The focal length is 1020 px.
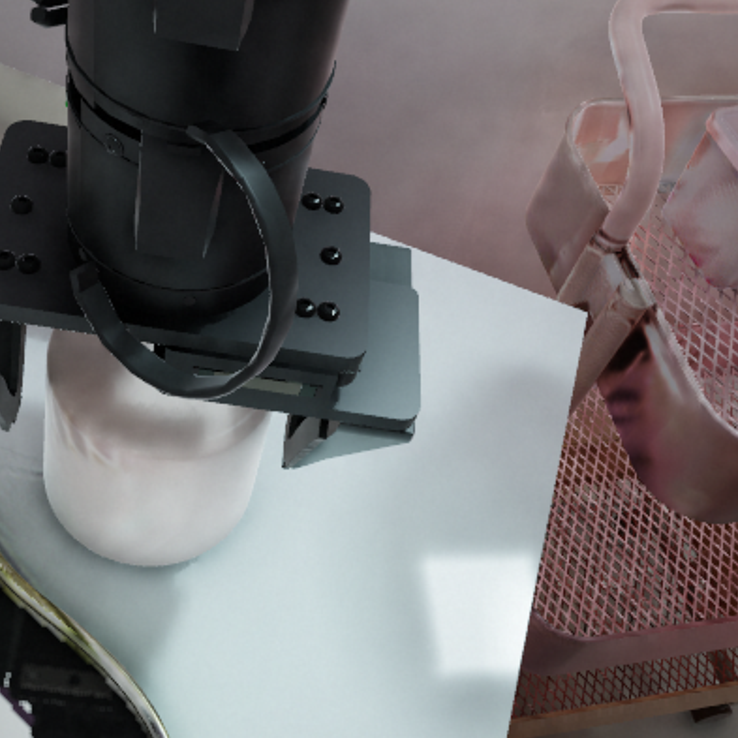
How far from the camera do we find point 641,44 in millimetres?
634

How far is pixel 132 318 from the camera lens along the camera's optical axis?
0.242 meters

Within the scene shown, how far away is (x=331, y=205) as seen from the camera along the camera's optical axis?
0.277 metres

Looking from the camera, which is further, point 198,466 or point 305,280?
point 198,466

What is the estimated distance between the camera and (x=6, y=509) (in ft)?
1.264

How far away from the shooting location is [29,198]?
0.254m

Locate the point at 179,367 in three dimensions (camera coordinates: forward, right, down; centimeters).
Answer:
(25.2, -4.7, 0.0)

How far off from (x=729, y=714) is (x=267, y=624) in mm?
1109

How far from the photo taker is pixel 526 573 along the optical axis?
0.425 metres

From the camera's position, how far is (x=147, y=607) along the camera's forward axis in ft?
1.241

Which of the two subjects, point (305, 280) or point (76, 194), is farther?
point (305, 280)

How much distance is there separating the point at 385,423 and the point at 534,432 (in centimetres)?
20.7

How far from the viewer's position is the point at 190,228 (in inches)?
8.26

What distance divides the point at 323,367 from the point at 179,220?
0.061 m

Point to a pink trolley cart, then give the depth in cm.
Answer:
(658, 130), 61.8 cm

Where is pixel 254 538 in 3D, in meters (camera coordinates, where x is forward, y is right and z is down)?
(0.404, -0.045, 0.066)

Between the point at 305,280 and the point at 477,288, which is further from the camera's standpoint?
the point at 477,288

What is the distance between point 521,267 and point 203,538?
0.676 m
